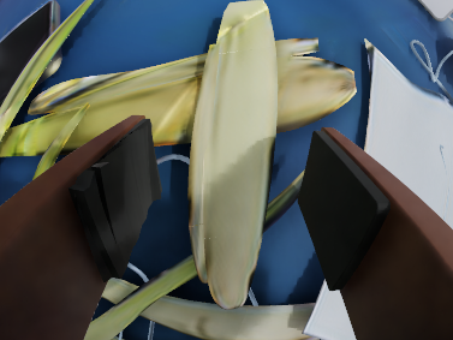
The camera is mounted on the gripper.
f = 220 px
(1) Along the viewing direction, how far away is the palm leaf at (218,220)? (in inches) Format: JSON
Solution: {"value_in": 2.8}
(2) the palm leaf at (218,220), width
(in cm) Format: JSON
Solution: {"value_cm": 3.0}
